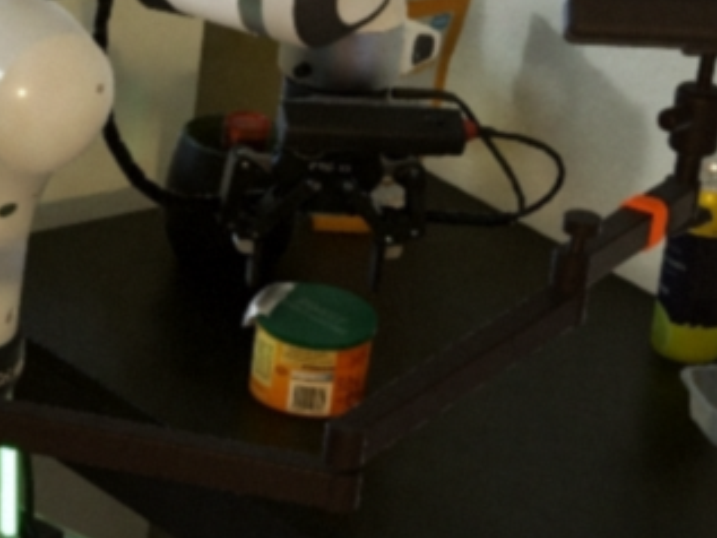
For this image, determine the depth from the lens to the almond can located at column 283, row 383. 3.65 m
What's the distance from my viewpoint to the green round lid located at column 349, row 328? 3.66 m
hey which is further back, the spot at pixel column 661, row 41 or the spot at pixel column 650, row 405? the spot at pixel column 650, row 405
